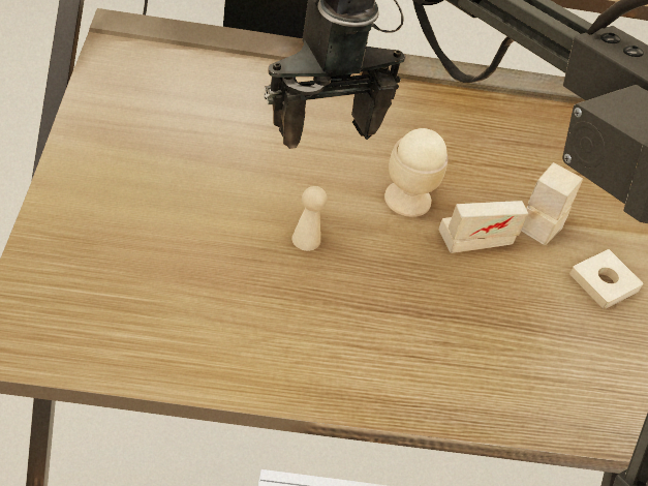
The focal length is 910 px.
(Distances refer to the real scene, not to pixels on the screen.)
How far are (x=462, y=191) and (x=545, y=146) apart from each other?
0.390ft

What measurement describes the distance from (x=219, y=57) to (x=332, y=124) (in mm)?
142

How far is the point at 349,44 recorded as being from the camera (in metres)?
0.613

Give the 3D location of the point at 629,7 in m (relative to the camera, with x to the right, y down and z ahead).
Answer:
(0.131, -0.101, 0.392)

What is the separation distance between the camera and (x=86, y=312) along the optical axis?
2.263ft

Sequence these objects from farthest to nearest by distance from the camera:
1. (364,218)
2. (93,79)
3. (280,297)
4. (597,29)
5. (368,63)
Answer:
(93,79) → (364,218) → (280,297) → (368,63) → (597,29)

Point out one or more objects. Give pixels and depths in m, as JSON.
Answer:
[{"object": "square block", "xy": [592, 280], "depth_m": 0.775}, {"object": "wooden block", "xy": [484, 214], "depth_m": 0.761}, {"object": "wooden cube", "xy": [552, 196], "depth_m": 0.777}, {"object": "wooden egg cup", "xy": [402, 200], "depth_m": 0.805}]

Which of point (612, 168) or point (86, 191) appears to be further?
point (86, 191)

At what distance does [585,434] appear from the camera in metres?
0.684

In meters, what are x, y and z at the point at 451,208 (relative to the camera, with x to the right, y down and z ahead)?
(0.114, -0.031, 0.822)

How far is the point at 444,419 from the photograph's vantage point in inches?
26.56

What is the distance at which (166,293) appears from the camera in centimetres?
71.3

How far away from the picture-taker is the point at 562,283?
0.781 metres

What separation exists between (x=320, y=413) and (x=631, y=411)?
0.793 feet

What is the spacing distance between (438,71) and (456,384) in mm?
385

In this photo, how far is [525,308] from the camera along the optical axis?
75.7 centimetres

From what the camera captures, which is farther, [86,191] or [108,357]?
[86,191]

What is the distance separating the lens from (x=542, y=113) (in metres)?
0.934
